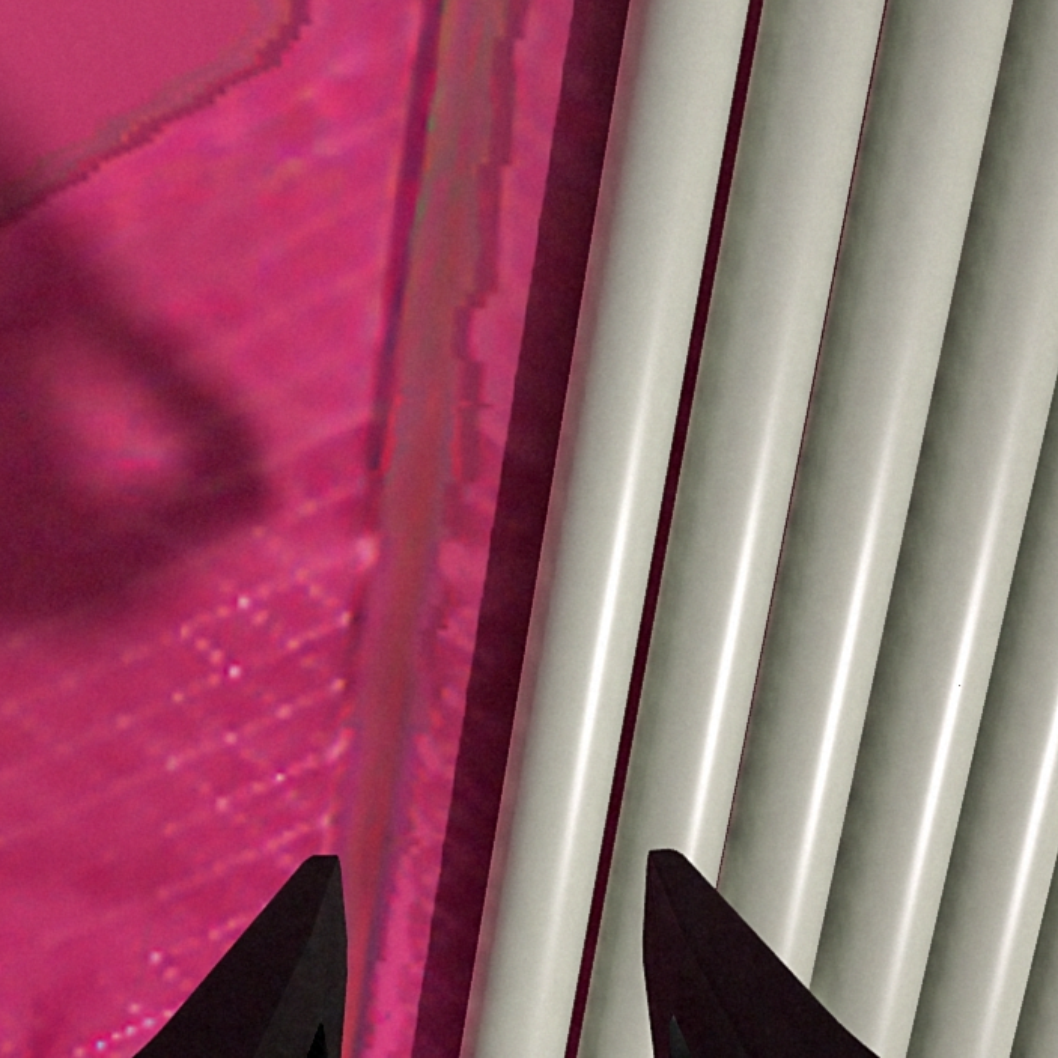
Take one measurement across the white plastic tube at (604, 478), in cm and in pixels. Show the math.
Actual size ≈ 1.7 cm
Edge pixels: (553, 470), (663, 488)
Size in the image = √((663 − 553)² + (488 − 470)²) = 111 px
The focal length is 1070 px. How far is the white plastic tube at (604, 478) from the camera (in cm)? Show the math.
Depth = focal length × actual size ÷ size in the image = 1070 × 1.7 ÷ 111 = 16.4 cm
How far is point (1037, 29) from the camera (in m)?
0.156
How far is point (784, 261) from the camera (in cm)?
15.8
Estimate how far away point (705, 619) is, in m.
0.165
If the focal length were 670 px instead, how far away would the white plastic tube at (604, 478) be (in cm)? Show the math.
Depth = focal length × actual size ÷ size in the image = 670 × 1.7 ÷ 111 = 10.3 cm
